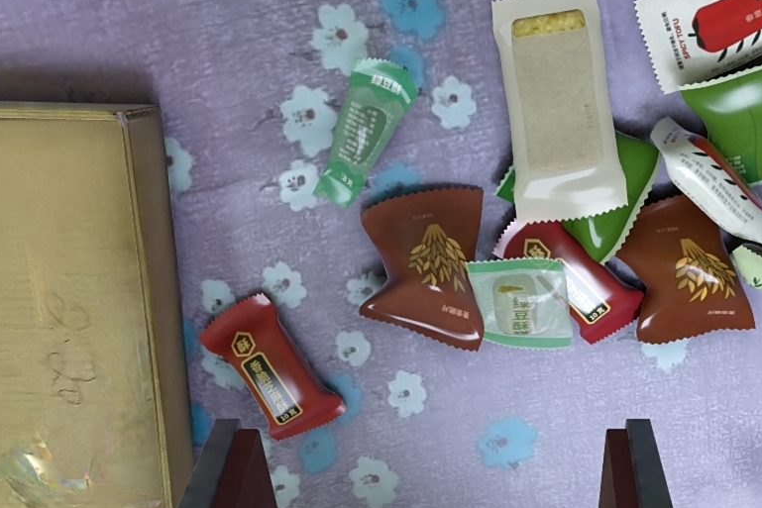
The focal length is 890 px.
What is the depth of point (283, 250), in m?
0.387
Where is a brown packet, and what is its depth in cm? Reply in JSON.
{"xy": [449, 223], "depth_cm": 37.4}
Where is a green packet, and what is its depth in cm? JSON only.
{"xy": [761, 109], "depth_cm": 35.1}
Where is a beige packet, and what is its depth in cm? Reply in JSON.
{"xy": [535, 76], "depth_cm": 35.0}
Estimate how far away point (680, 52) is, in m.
0.360
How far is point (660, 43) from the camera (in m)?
0.361
